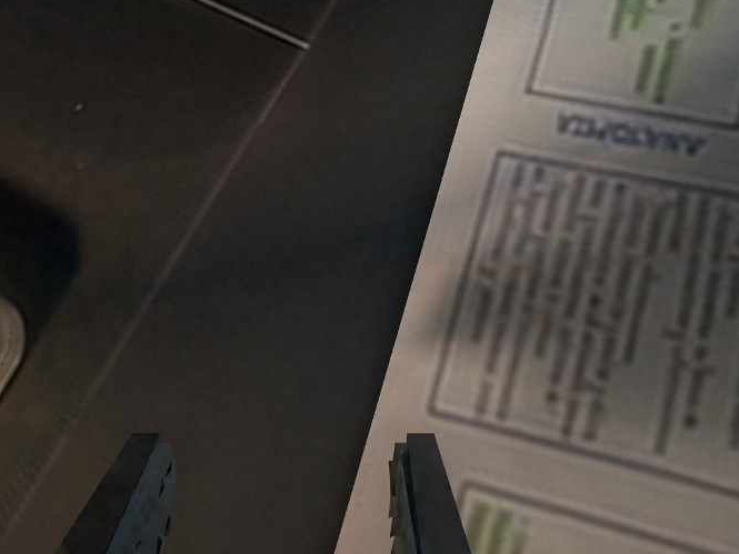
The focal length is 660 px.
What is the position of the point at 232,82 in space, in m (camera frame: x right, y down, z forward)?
(-0.041, -0.059, 0.195)

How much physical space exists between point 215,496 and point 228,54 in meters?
0.128

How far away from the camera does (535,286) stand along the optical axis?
6.29 inches

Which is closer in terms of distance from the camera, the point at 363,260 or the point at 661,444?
the point at 661,444

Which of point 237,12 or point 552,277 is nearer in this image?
point 552,277

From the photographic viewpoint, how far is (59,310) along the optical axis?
0.182 m

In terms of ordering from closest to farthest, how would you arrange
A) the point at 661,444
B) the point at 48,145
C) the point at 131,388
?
the point at 661,444 → the point at 131,388 → the point at 48,145

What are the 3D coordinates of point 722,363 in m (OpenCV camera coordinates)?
(0.079, 0.019, 0.149)

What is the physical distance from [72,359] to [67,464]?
2.8 cm

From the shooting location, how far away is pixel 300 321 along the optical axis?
0.561 ft

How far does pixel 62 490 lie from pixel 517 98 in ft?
0.512

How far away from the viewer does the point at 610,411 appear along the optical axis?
0.490 ft

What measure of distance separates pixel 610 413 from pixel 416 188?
0.074m

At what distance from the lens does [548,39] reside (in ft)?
0.585

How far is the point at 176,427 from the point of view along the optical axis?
0.550 feet

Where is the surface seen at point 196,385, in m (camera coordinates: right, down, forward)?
(-0.045, 0.028, 0.170)

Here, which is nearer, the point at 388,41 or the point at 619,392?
the point at 619,392

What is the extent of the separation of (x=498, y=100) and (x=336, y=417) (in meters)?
0.093

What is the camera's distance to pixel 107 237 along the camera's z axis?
0.186 meters

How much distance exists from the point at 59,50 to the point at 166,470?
164 millimetres

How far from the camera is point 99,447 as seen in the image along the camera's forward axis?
0.169 metres

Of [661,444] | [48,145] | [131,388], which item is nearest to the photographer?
[661,444]

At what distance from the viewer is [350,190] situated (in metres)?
0.179
